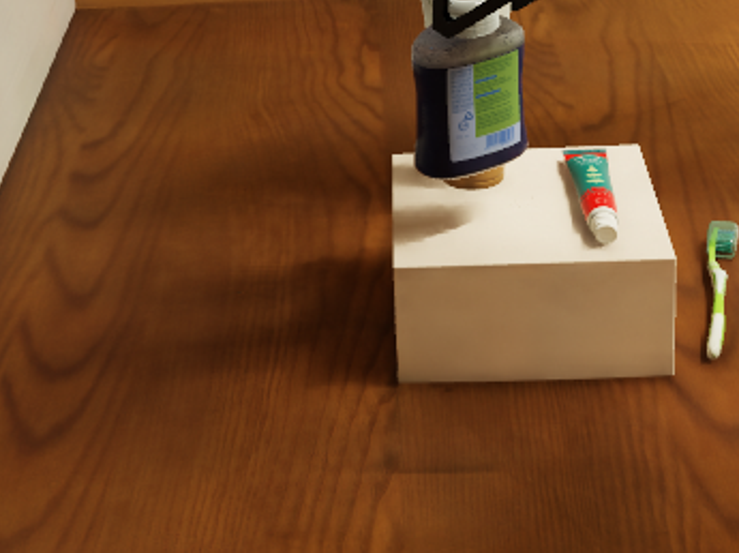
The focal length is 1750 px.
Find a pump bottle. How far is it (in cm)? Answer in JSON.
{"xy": [459, 101], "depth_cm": 118.0}
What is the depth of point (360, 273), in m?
1.386
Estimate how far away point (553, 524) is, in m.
1.070
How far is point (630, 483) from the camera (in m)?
1.102
